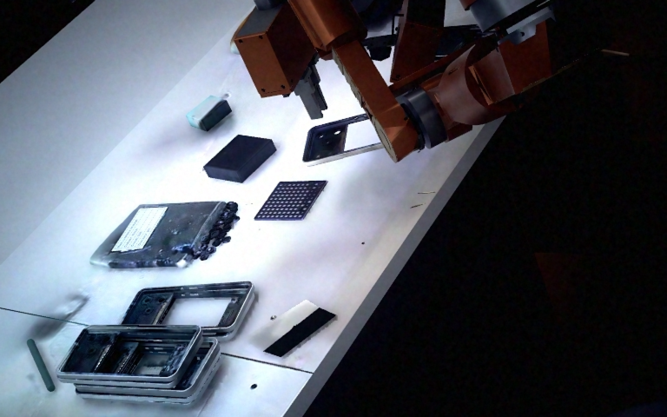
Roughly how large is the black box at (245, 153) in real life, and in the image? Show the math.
Real size: about 8.7 cm
Opposite edges: (218, 178), (262, 138)
Apparent size = sqrt((262 - 218)^2 + (178 - 138)^2) = 59 px
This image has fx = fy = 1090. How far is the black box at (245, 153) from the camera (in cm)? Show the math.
Distance from the camera = focal length * real size / apparent size = 1090 * 8.7 / 59 = 160.7 cm
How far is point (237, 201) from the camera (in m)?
1.515
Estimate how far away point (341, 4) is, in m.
1.168
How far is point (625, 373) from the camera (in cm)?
193.2
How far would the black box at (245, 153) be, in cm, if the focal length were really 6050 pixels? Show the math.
Distance from the camera = focal length * real size / apparent size = 6050 * 8.7 / 59 = 892.1 cm
